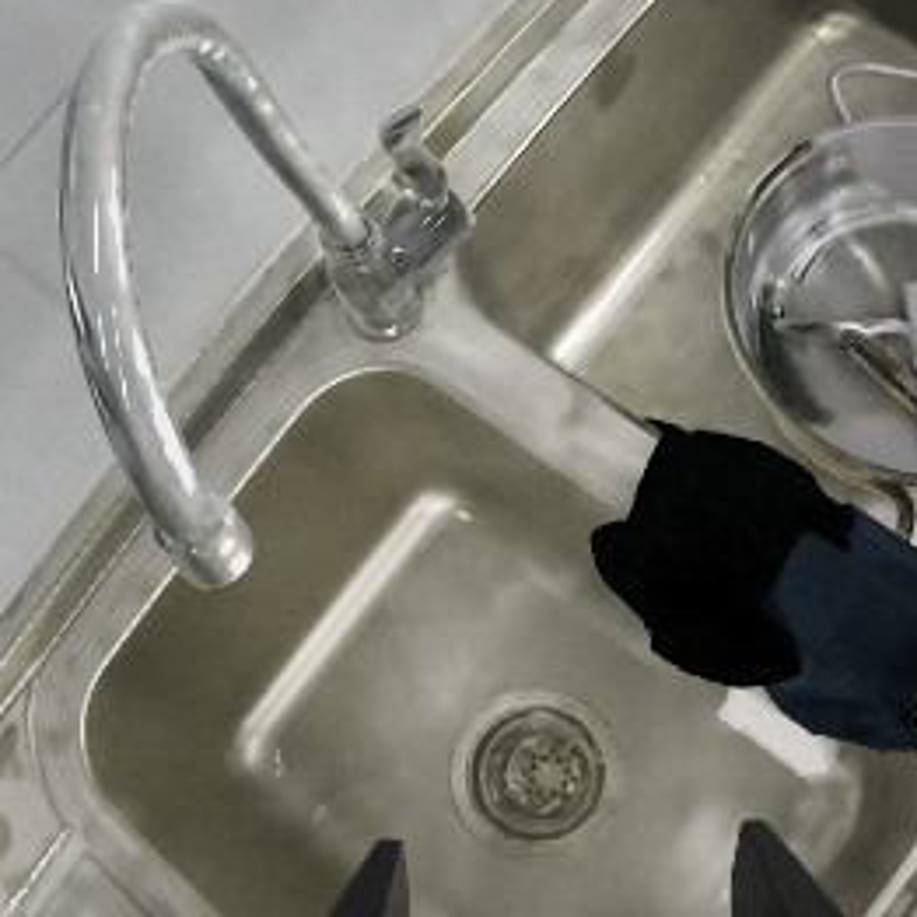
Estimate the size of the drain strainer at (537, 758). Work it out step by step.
True span ≈ 8.9 cm
Edges: (537, 707), (537, 843)
Apparent span = 843 - 707 = 136 px
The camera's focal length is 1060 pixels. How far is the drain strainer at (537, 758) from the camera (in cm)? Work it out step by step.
Depth = focal length × true span / apparent span = 1060 × 8.9 / 136 = 69.4 cm
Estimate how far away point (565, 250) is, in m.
0.68
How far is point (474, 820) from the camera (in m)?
0.64
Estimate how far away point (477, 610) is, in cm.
67.9
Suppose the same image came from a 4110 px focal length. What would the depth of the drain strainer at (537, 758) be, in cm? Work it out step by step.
Depth = focal length × true span / apparent span = 4110 × 8.9 / 136 = 269.0 cm
